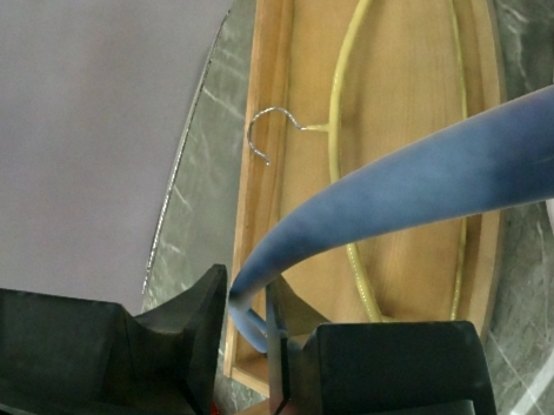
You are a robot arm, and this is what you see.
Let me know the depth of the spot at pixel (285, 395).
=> Close to 2.3in.
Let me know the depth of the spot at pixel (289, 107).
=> Close to 14.0in.
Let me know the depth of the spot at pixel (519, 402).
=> Close to 7.9in.
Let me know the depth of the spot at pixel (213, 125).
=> Close to 17.4in.
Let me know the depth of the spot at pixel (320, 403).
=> Close to 1.3in.
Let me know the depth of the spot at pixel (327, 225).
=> Close to 1.9in.
